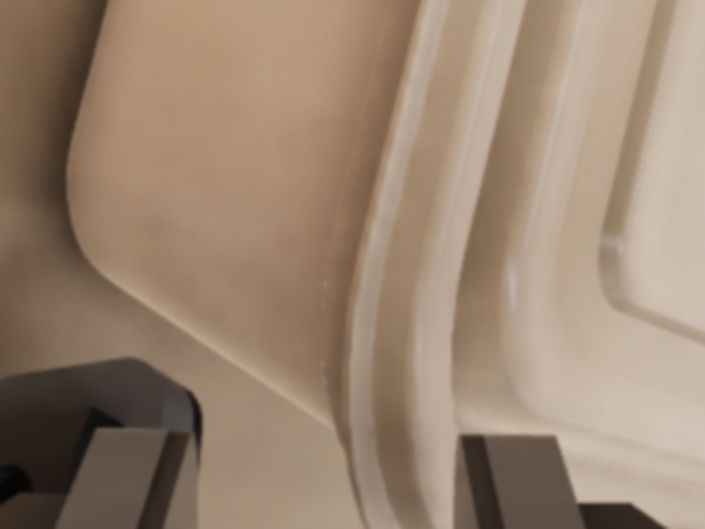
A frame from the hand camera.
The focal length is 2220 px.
Operator: Distance from camera to the point at (394, 267): does it exceed 40cm? (yes/no)
Robot: No.
Operator: Distance from camera to the point at (207, 349): does it exceed 13cm? (yes/no)
Robot: Yes.
Operator: Distance from camera to the point at (136, 282): does it exceed 35cm? (yes/no)
Robot: No.
Operator: Distance from camera to the point at (415, 446): does it exceed 10cm? (yes/no)
Robot: Yes.
Operator: Distance from camera to the point at (617, 463): does it exceed 40cm? (yes/no)
Robot: No.
Operator: Distance from camera to the point at (325, 190): does it exceed 30cm? (yes/no)
Robot: No.
Operator: How much is the distance from the point at (207, 349) to the point at (394, 267)? Measure in cm.
Robot: ~7.7cm.
